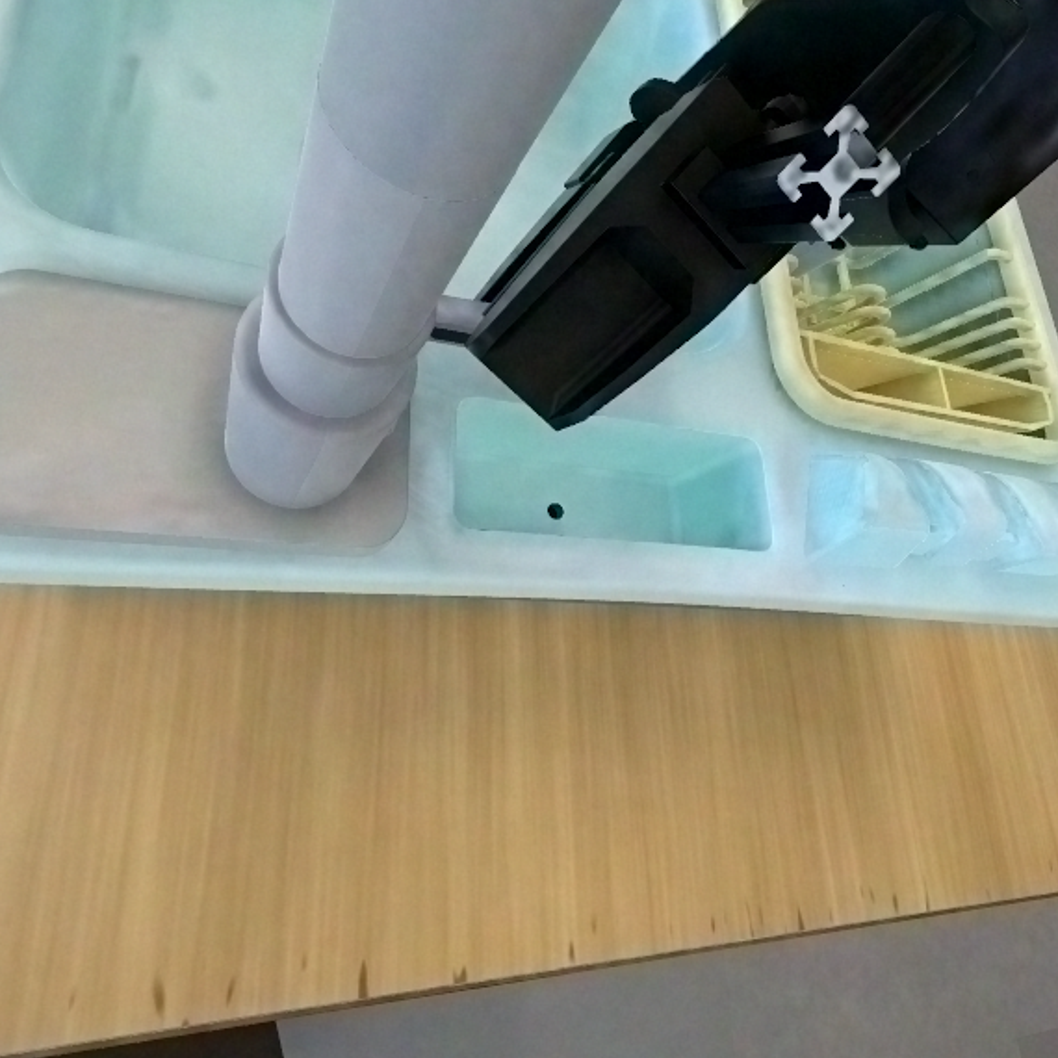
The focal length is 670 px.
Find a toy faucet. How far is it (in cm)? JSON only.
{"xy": [65, 453], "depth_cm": 12.2}
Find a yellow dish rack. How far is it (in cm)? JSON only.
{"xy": [841, 388], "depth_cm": 20.3}
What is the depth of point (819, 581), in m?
0.19
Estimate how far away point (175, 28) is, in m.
0.23
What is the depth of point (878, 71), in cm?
7.3
